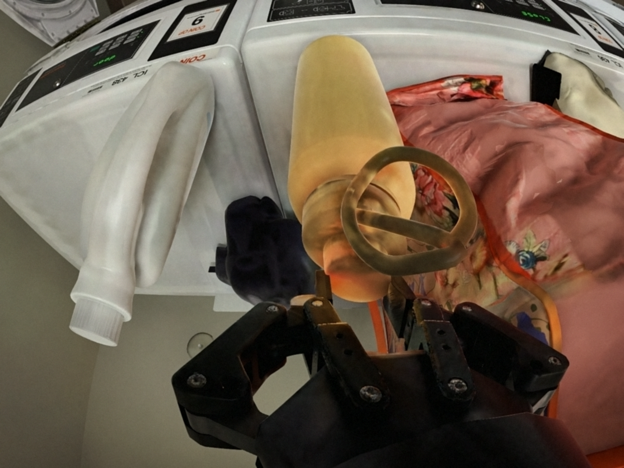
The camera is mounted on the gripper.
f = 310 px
Q1. Range to the white jug located at column 164, row 117?
A1. about 227 mm

Q2. What's the range from the camera to the spot at pixel column 82, row 16?
A2. about 632 mm

Q3. nearer the camera? the spot at pixel column 520, row 455 or the spot at pixel column 172, row 166
A3. the spot at pixel column 520, row 455

Q4. The spot at pixel column 440, row 218 farther than the spot at pixel column 521, row 303 by?
A4. about 125 mm

Q5. Tell me the distance from the viewpoint to the spot at pixel column 537, row 153.
A5. about 207 mm

Q6. How far back from the lens is the spot at pixel column 225, row 343?
A6. about 95 mm

Q7. Compute the norm of the vector from the spot at pixel column 172, row 166 to the white jug located at column 164, row 117.
A7. about 51 mm

